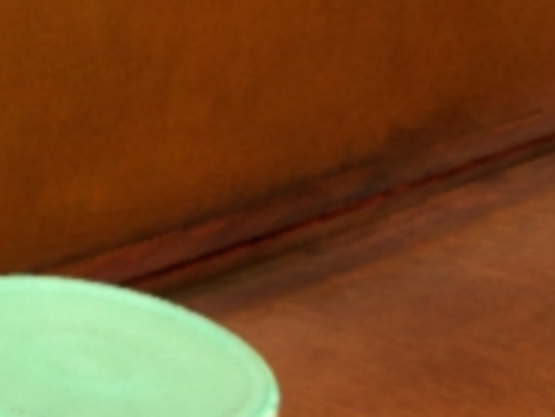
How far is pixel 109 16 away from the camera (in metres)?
0.804

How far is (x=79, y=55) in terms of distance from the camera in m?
0.796

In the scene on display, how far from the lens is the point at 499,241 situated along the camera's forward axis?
39.94 inches

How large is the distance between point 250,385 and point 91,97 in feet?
0.712

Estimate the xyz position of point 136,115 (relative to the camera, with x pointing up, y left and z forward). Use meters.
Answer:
(0.027, 0.041, 0.829)

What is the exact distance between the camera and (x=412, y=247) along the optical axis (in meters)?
1.002

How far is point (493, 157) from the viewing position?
1.061 meters

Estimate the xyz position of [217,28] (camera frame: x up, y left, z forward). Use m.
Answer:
(0.054, 0.018, 0.851)

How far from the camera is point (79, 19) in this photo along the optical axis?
2.599 feet

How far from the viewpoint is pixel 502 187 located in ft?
3.565

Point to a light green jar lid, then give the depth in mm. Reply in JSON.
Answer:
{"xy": [106, 415], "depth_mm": 580}

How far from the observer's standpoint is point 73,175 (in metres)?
0.811
